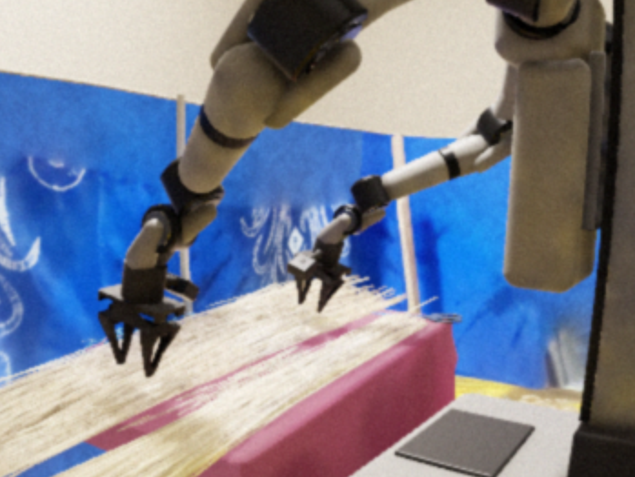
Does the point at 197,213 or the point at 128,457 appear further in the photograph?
the point at 197,213

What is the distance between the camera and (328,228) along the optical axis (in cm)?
111.3

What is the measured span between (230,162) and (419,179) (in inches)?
21.78

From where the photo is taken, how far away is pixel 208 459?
0.602 m

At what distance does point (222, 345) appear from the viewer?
970 mm

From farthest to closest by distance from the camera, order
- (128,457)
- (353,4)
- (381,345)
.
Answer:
(381,345), (128,457), (353,4)

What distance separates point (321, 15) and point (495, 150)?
69.3 cm

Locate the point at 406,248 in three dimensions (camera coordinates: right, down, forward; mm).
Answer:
(240, 27, 1590)

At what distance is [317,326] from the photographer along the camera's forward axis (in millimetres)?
1160

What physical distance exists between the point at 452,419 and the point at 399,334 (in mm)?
263

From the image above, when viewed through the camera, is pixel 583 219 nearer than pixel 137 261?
Yes

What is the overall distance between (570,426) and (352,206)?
551 mm

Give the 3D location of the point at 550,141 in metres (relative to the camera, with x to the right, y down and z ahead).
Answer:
(0.269, -0.116, 0.649)

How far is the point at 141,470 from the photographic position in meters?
0.547

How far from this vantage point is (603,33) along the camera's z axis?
722 millimetres

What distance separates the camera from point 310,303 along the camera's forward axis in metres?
1.287

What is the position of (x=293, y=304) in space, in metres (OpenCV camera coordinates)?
(-0.051, 0.138, 1.242)

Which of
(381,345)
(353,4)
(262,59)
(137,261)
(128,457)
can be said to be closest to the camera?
(353,4)

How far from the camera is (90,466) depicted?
54.2cm

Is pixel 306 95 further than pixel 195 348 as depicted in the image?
No

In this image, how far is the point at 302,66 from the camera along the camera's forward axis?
463mm

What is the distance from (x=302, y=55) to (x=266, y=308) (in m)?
0.774

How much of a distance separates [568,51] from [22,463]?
76.4 cm
